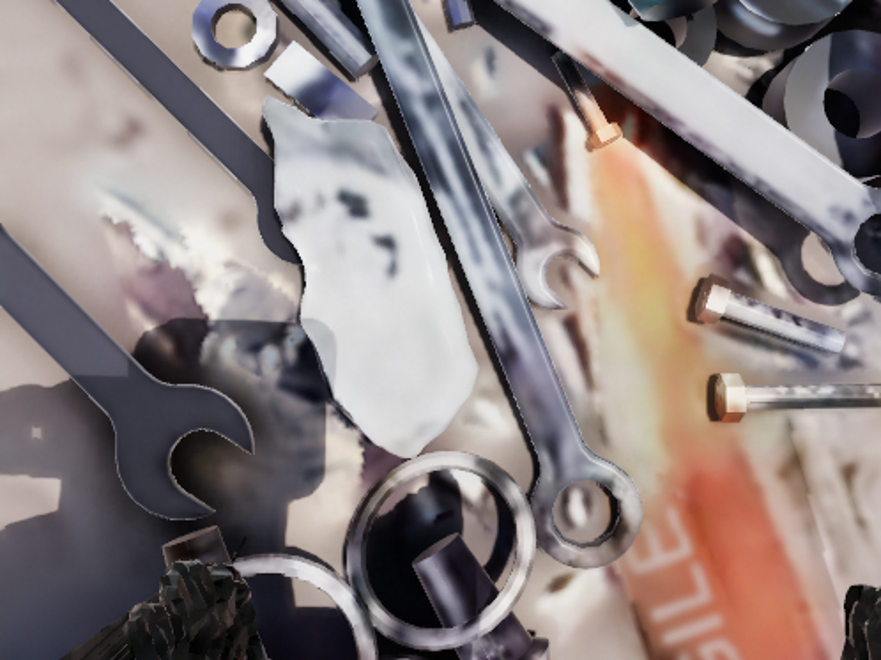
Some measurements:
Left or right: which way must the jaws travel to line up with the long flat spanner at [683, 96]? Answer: Right.
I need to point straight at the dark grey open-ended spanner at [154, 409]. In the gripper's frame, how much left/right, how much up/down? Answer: 3.8 inches to the left, 2.5 inches down.
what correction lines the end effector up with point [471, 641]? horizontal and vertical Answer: 0.8 inches to the left, 4.0 inches down.
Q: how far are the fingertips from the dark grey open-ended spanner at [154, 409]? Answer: 6.7 inches.
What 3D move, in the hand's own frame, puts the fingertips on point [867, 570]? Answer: 2.9 inches to the right, 4.3 inches down, 5.1 inches forward.
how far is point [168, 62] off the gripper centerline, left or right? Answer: 3.8 inches to the left.
